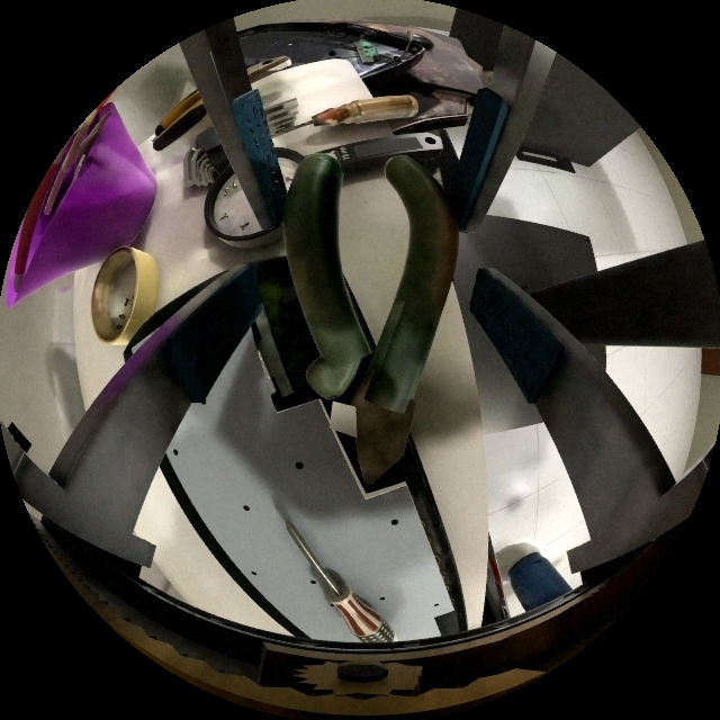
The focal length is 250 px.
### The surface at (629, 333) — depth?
239 mm

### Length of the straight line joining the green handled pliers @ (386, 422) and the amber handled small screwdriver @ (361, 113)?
219 mm

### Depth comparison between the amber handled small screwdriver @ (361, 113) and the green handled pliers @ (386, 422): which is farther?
The amber handled small screwdriver

